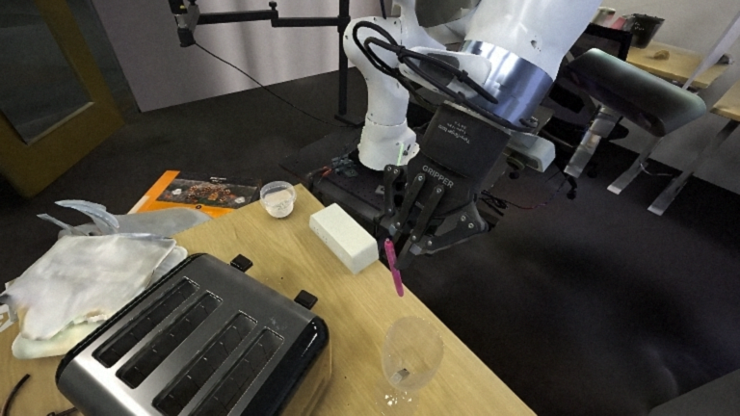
the white plastic bag at pixel x=69, y=286 depth (centimeters): 57
viewer distance to the clear wine glass at pixel x=407, y=338 (centimeters): 49
camera range to the pink pen at pixel x=387, y=243 (centimeters): 33
the white plastic bag at pixel x=69, y=286 to the clear plastic cup at pixel x=279, y=194 straight line (centimeters): 46
the clear plastic cup at pixel x=279, y=194 distance from viewpoint (centimeters): 88
viewer distance to the white box at pixel x=356, y=247 (centimeters): 73
estimated depth of the spot at pixel x=219, y=201 (centimeters): 108
